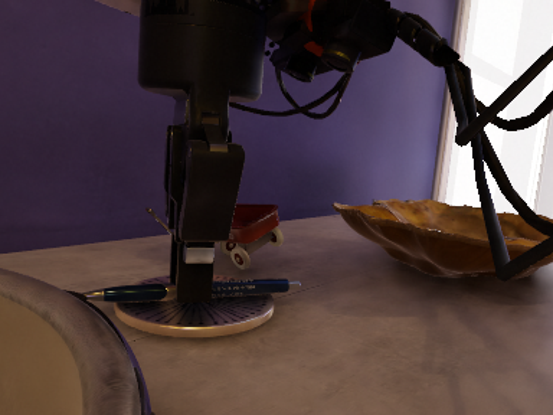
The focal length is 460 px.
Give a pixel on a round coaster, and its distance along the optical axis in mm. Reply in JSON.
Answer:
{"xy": [208, 319], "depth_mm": 276}

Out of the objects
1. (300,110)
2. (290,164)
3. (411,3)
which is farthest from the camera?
(411,3)

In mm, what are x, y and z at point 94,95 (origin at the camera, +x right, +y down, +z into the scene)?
(-182, -112, 470)

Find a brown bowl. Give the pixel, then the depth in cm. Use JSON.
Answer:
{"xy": [450, 248], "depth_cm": 35.6}

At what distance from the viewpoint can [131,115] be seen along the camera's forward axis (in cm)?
50.4

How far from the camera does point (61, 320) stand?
9.8 cm

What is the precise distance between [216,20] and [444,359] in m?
0.225

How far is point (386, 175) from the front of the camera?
3.152ft

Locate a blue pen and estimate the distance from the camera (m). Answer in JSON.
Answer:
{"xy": [118, 293], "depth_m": 0.287}

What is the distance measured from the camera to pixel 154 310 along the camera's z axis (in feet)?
0.931

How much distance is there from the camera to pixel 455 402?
216mm

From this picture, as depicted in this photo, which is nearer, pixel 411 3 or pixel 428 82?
pixel 411 3

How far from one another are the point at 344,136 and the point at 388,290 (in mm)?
481

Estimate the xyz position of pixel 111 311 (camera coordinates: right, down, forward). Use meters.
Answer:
(-0.105, 0.066, 0.298)

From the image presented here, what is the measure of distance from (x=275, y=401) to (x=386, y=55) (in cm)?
80.6

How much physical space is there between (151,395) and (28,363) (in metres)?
0.110

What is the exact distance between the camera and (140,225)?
0.533m

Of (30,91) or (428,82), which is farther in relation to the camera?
(428,82)

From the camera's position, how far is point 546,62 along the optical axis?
15.5 centimetres

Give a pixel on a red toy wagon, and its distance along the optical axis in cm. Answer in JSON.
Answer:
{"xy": [248, 237], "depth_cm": 39.3}

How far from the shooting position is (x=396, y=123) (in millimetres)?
959
